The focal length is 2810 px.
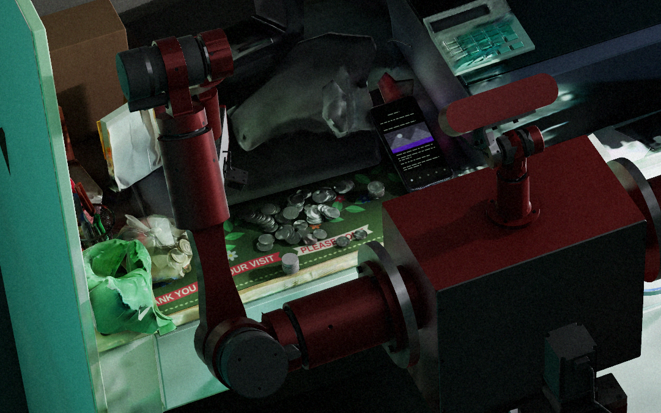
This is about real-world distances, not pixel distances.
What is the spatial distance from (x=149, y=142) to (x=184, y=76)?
2.157 ft

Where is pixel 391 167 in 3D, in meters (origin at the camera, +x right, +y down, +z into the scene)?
(0.095, -0.060, 4.353)

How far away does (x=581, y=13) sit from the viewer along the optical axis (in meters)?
4.324

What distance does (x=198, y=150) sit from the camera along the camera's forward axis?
144.37 inches

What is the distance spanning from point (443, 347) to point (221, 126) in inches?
22.25

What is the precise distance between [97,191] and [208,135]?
664 mm

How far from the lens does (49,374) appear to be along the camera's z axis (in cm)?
460.9

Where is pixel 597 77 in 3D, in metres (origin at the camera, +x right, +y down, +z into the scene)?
(0.406, -0.197, 4.283)

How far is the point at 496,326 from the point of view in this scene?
12.215 feet

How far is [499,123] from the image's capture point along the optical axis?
361.5 centimetres

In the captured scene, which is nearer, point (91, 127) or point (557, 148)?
point (557, 148)

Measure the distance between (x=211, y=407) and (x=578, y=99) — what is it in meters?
1.212

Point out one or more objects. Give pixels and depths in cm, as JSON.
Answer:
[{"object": "grey plastic bag", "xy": [331, 68], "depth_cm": 439.9}, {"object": "calculator", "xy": [469, 49], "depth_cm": 426.4}, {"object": "green plastic bag", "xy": [119, 308], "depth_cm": 406.4}, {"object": "black smartphone", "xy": [402, 114], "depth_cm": 437.3}]

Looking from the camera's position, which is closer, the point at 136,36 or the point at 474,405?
the point at 474,405

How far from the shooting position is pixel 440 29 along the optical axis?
4.294 meters

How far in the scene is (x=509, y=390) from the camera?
3.825 m

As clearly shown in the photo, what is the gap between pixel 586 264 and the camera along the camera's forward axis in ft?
12.174
